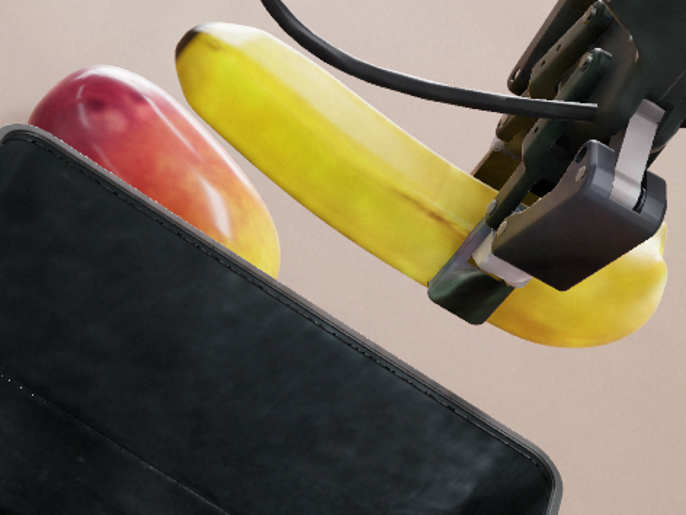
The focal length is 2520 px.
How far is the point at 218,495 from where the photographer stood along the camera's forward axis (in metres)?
0.964

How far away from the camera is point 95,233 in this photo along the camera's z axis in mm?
913

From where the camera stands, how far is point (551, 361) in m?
1.152

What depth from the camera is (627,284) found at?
32.87 inches

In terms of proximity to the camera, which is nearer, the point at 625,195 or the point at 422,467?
the point at 625,195

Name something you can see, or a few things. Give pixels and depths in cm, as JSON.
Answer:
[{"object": "yellow banana", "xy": [265, 99], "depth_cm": 80.9}]

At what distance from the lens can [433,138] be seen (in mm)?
1222

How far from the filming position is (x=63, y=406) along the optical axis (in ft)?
3.139

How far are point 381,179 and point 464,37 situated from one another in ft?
1.657

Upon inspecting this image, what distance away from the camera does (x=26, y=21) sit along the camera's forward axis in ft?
3.651

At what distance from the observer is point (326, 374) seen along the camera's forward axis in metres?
0.925

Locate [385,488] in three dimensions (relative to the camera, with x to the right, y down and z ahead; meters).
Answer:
(0.016, 0.087, 0.947)

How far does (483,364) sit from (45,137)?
0.974 ft

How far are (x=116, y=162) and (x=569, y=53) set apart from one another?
26.9 centimetres

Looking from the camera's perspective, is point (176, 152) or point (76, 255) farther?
point (176, 152)

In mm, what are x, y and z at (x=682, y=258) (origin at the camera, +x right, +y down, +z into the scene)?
(170, 0, 1270)

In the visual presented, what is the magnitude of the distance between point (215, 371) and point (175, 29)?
0.915 feet

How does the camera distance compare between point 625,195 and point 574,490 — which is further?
point 574,490
